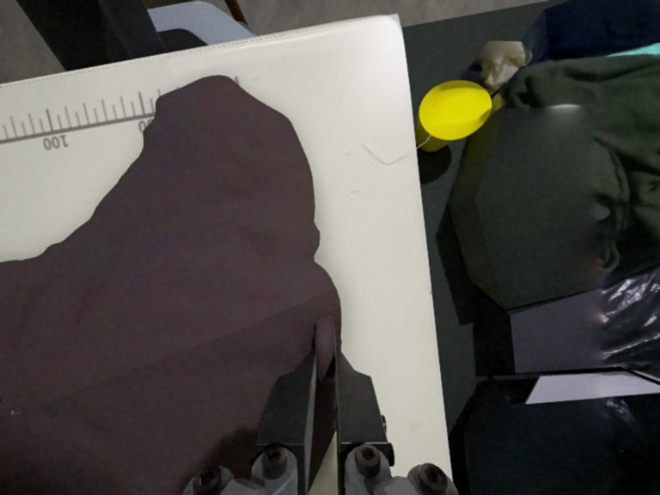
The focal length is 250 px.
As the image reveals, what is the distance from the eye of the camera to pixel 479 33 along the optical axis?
805 millimetres

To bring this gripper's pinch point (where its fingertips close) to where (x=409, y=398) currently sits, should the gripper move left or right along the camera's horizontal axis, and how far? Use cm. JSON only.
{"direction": "right", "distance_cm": 4.6}

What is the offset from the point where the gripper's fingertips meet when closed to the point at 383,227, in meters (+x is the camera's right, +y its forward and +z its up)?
(0.030, 0.005, 0.061)

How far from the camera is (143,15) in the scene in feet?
1.449

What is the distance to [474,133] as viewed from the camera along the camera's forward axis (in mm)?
797

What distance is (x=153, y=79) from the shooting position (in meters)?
0.125

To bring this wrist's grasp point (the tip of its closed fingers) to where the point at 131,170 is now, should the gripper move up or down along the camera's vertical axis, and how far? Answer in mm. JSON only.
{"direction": "up", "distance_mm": 90}

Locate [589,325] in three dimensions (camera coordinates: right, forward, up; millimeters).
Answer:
(711, 681, -213)

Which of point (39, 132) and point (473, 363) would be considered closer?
point (39, 132)

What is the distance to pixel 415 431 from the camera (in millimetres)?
142

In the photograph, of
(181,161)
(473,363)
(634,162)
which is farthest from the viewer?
(473,363)

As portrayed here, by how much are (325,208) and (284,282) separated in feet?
0.142

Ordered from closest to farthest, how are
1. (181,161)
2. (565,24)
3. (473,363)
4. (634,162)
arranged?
(181,161) < (634,162) < (565,24) < (473,363)

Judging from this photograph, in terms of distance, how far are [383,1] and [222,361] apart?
1112 millimetres

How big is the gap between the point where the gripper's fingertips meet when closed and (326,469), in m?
0.082

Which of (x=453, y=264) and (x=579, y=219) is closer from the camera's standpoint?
(x=579, y=219)

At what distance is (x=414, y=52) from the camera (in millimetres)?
817

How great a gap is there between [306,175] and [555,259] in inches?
30.20

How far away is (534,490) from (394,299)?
40.35 inches

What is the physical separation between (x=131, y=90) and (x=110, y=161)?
38 mm

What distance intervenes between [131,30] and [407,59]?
758mm

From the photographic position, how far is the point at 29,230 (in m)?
0.136

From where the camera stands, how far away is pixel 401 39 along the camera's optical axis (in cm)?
11.9

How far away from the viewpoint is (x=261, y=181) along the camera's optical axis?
12.0 centimetres

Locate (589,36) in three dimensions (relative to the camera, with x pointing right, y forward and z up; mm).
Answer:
(646, 621, 526)

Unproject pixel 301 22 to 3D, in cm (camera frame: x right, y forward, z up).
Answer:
(-9.4, 81.8, 73.7)
